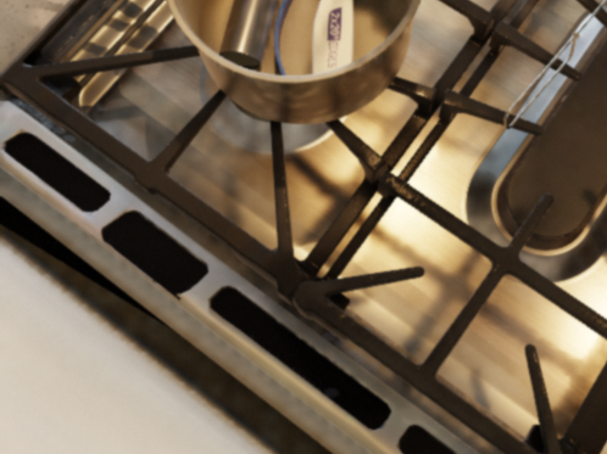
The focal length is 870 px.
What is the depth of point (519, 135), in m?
0.711
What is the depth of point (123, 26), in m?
0.718
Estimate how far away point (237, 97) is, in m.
0.611
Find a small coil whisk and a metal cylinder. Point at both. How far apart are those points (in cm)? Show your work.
Small coil whisk: pixel (518, 101), depth ~ 62.1 cm
Metal cylinder: pixel (254, 7), depth ~ 63.4 cm
Offset in the image plane ~ 20.3 cm
Depth offset = 63.4 - 62.1 = 1.3 cm
Total distance = sqrt(offset in the image plane**2 + depth offset**2) = sqrt(20.3**2 + 1.3**2) = 20.3 cm
